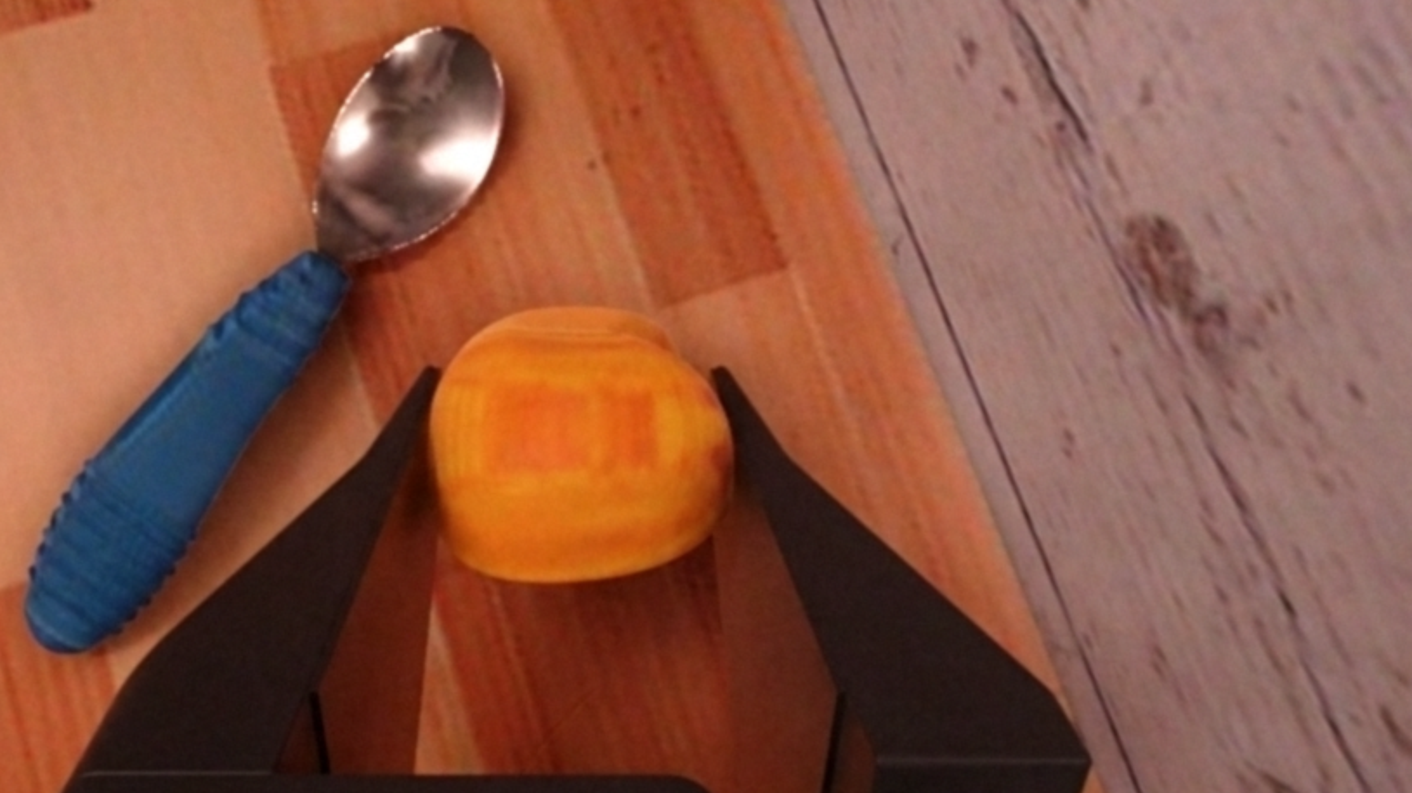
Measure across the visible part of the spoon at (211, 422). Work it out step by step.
True size ≈ 14.0 cm
Endpoints: (47, 650), (483, 45)
Apparent size = sqrt((483 - 47)^2 + (650 - 45)^2) = 746 px
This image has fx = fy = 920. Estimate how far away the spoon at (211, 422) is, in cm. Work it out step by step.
Distance = focal length * true size / apparent size = 920 * 14.0 / 746 = 17.3 cm
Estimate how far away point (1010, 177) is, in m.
0.144
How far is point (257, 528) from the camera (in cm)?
17.8
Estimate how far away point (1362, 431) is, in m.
0.098
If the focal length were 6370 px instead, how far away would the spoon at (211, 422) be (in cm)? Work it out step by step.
Distance = focal length * true size / apparent size = 6370 * 14.0 / 746 = 119.5 cm
